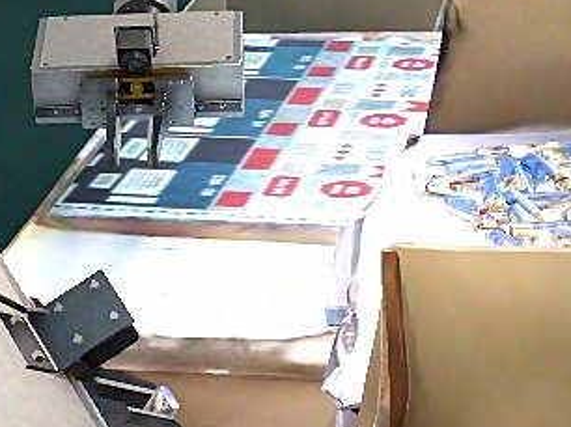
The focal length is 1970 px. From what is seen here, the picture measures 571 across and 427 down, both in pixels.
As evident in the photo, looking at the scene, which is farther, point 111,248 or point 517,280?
point 111,248

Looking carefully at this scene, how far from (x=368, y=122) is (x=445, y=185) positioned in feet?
1.805

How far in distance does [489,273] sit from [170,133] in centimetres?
89.4

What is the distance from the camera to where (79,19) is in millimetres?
1459

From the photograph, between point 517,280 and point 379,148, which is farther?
point 379,148

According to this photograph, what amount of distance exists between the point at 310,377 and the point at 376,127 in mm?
453

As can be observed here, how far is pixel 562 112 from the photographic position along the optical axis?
4.067ft

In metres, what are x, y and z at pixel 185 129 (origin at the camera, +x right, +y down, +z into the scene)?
(-0.087, -0.073, 1.718)

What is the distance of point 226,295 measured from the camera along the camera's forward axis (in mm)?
1363

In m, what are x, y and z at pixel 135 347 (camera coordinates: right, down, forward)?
(-0.099, 0.089, 1.308)

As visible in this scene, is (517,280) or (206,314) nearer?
(517,280)

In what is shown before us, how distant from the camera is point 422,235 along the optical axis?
1.120 meters

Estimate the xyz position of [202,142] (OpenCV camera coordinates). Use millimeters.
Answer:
(-71, -60, 1683)

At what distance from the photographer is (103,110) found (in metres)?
1.396

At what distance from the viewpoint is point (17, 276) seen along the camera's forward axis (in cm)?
140.5

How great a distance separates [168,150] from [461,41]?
1.570 feet

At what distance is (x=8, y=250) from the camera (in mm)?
1460

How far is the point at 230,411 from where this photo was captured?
1.254m

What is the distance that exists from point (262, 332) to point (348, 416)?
0.344 metres

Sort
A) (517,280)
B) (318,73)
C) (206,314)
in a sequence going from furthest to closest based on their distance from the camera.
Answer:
1. (318,73)
2. (206,314)
3. (517,280)

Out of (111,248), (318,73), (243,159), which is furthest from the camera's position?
(318,73)

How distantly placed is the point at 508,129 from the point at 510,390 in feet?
1.301

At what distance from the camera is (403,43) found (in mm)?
1968
